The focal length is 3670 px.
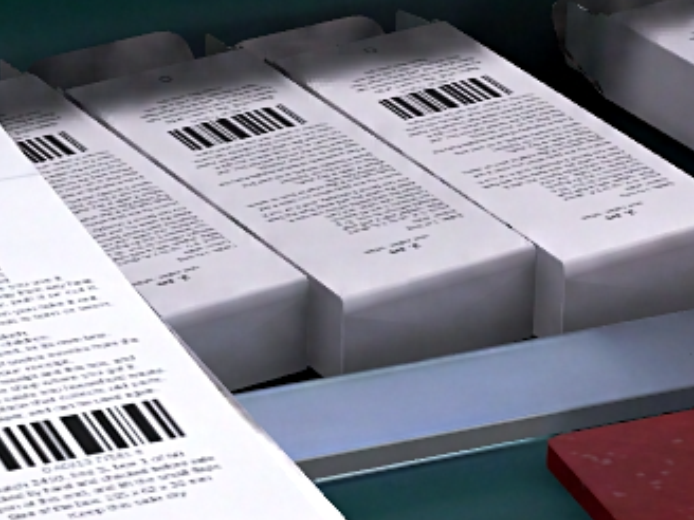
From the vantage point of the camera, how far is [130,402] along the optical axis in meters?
0.677

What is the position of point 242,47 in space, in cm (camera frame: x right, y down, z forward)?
(-3.2, -6.5, 112.5)

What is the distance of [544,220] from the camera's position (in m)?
1.011

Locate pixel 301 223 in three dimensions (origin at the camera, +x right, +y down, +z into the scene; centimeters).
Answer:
(-1.2, -1.0, 100.8)

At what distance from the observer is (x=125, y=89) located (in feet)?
3.561

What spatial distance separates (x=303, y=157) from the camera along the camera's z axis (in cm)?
104.5

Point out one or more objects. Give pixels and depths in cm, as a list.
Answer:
- metal rail [627, 375]: 97.3 cm

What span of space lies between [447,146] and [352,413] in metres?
0.127

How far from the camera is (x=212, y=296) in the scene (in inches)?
38.10

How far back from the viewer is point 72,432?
2.187 ft

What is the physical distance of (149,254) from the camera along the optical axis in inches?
38.94

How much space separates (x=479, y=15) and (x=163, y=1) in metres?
0.105

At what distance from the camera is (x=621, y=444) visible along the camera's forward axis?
0.936 metres
